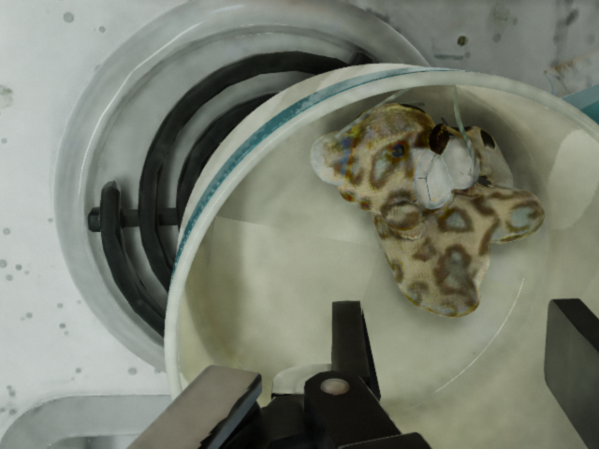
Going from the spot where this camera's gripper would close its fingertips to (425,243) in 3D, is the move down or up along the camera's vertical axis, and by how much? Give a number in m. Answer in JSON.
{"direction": "up", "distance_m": 0.020}

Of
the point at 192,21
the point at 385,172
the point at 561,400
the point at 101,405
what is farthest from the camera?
the point at 101,405

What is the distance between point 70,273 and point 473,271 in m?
0.123

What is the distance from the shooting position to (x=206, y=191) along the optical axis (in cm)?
16.2

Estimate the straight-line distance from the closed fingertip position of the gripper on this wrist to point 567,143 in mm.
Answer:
57

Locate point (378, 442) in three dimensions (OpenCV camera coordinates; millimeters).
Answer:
(11, 30, 97)

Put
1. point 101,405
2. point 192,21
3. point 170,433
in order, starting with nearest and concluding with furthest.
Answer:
point 170,433, point 192,21, point 101,405

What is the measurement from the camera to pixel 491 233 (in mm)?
195

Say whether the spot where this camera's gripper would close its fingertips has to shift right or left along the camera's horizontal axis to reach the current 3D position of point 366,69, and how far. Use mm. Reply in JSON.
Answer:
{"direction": "left", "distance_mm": 19}

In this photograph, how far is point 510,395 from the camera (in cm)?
22.0

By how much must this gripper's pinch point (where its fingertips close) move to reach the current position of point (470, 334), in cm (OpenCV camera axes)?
(2.1, 1.2, 6.7)

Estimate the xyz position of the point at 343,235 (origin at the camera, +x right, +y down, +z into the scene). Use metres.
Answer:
(0.014, 0.003, 0.218)

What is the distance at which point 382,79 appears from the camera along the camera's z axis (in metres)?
0.147

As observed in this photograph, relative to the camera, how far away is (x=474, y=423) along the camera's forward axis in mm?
221

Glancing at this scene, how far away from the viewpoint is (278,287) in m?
0.219

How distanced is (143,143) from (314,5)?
6.6 cm

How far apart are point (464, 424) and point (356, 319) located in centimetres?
9.2

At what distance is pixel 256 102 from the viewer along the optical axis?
205 mm

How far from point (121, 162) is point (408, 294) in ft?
0.312

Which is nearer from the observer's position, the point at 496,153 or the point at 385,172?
the point at 385,172

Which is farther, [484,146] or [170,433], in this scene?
[484,146]

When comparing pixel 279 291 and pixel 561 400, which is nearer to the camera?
pixel 561 400

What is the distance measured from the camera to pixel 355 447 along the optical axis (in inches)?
3.79

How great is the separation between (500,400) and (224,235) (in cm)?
10.0

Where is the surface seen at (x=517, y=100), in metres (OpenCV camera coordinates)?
(0.052, -0.030, 0.170)

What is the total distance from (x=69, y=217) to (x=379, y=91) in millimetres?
112

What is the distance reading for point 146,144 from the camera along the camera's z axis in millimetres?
215
